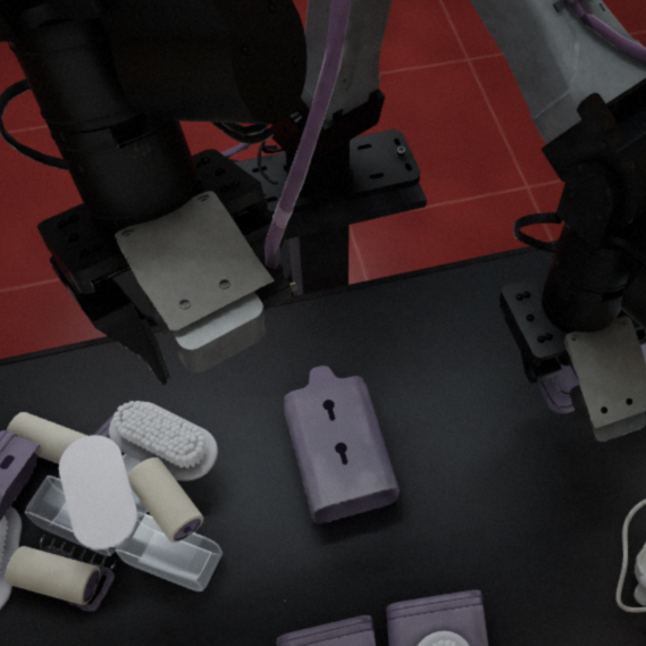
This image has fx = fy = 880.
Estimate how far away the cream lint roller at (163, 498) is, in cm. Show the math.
True span ≈ 6.8 cm
Opposite edges: (138, 464), (190, 534)
Span in the image = √((190 − 138)² + (534 − 464)²) = 87 px
Distance from the camera = focal length × true span ÷ span in the image = 880 × 6.8 ÷ 87 = 68.8 cm
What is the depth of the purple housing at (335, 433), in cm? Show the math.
True span ≈ 13.1 cm
Opposite edges: (316, 366), (358, 514)
Span in the image = √((358 − 316)² + (514 − 366)²) = 154 px
Distance from the camera = focal length × true span ÷ span in the image = 880 × 13.1 ÷ 154 = 74.9 cm
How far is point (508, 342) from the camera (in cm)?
84.7
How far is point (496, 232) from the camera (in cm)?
183.2
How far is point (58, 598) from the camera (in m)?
0.690
